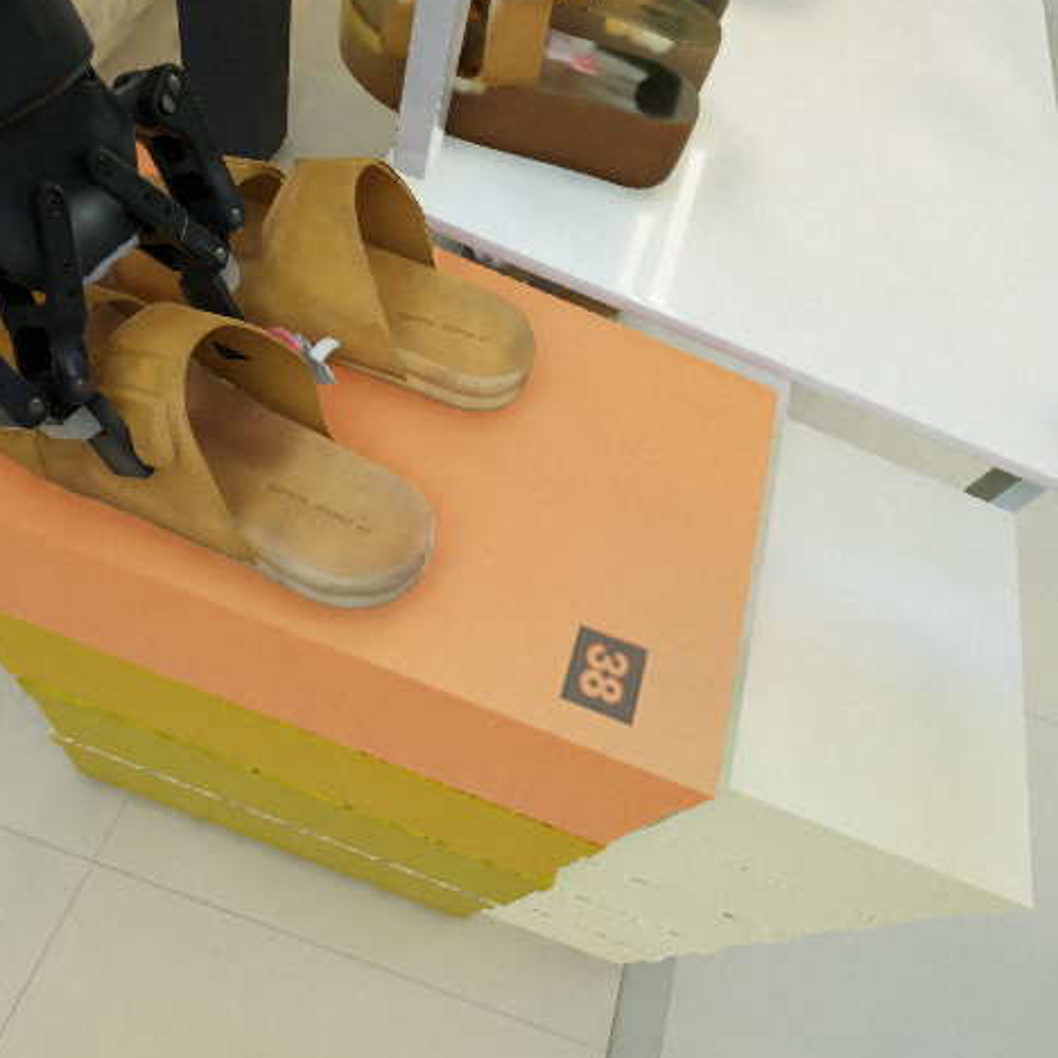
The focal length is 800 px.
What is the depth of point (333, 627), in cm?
36.0
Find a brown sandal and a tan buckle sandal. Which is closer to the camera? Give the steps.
Brown sandal: pixel (315, 527), depth ≈ 35.0 cm
Tan buckle sandal: pixel (514, 59), depth ≈ 47.4 cm
Depths: 35.0 < 47.4
Answer: brown sandal
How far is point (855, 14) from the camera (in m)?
0.74
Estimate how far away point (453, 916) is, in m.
0.82
